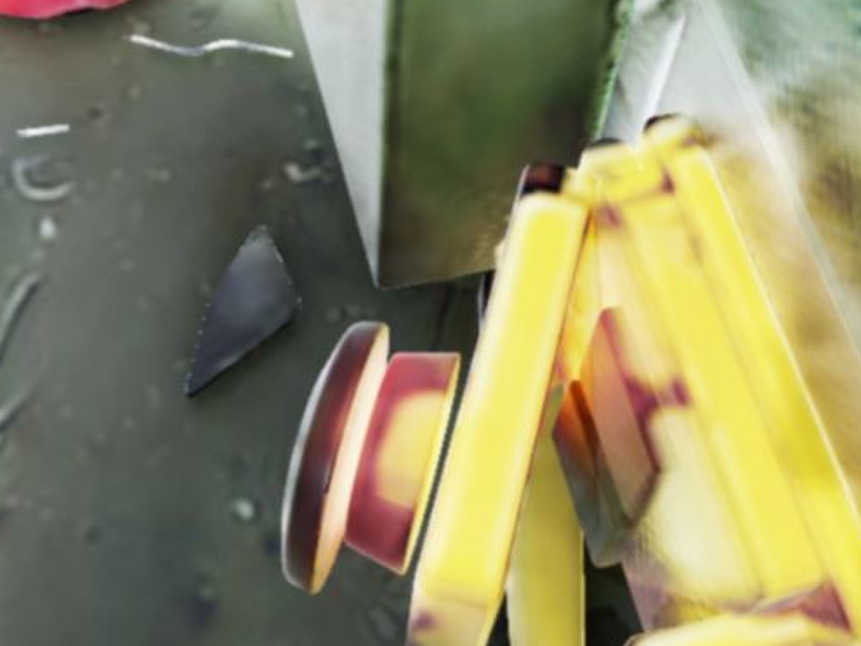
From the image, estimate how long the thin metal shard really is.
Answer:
~3.4 cm
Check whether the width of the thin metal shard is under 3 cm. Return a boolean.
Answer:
true
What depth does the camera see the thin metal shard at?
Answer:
~26.1 cm
